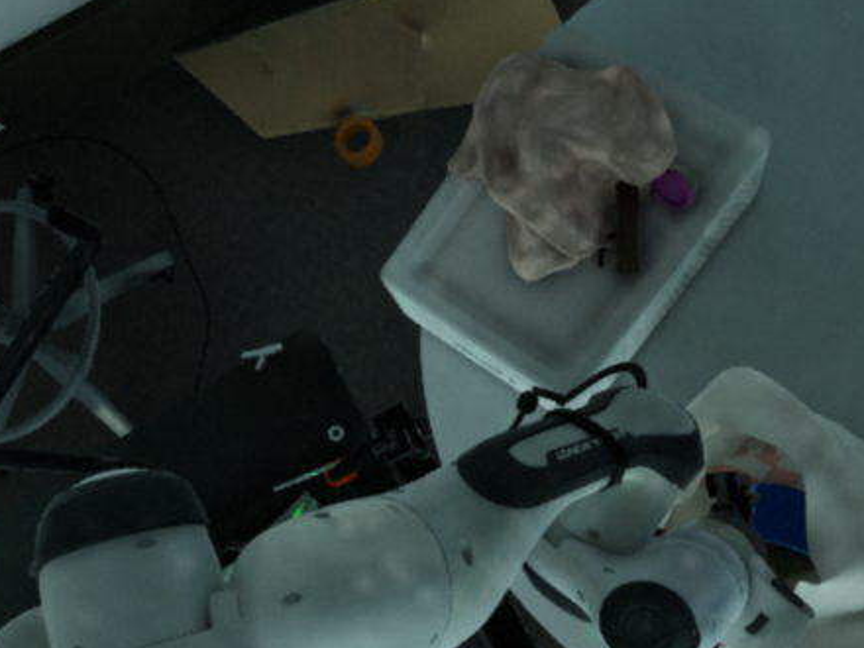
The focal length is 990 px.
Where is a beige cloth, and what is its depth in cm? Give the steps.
Location: (548, 160)
Opposite edges: (491, 196), (651, 88)
Apparent span = √((651 − 491)² + (196 − 88)²) = 193 px
True span ≈ 18.4 cm
Distance from the camera = focal length × true span ÷ apparent span = 990 × 18.4 ÷ 193 = 94.4 cm
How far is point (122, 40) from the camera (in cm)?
212.3
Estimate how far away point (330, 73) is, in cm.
210.6
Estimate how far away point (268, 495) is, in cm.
129.8
